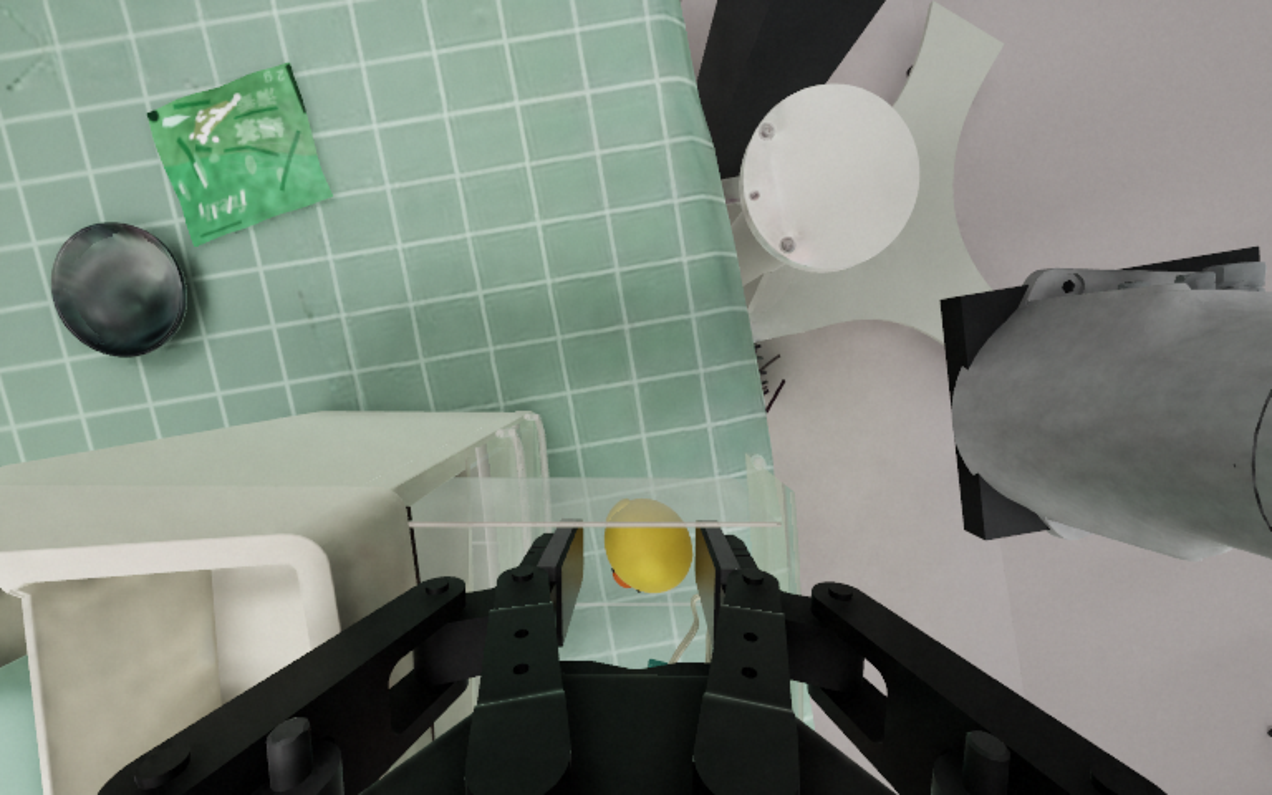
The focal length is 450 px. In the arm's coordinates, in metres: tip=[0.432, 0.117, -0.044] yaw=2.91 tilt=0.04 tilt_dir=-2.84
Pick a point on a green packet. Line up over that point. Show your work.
Green packet: pixel (245, 138)
Spot straight below the gripper: (638, 546)
Offset right in the image ≈ -0.252 m
Offset up in the image ≈ 0.205 m
Image right, in the arm's axes = (cos(yaw), sin(yaw)) = (cos(2.91), sin(2.91)) = (-0.973, 0.230)
Image up, in the arm's axes = (-sin(yaw), cos(yaw)) = (-0.230, -0.973)
Move = offset right × image right + offset up × image up = -0.252 × (-0.973, 0.230) + 0.205 × (-0.230, -0.973) = (0.198, -0.257) m
Goal = tip + move = (0.432, 0.117) + (0.198, -0.257) = (0.630, -0.140) m
Length of the move = √(0.198² + (-0.257)²) = 0.324 m
Lined up before the move (within 0.02 m)? 0.324 ≥ 0.02, so no
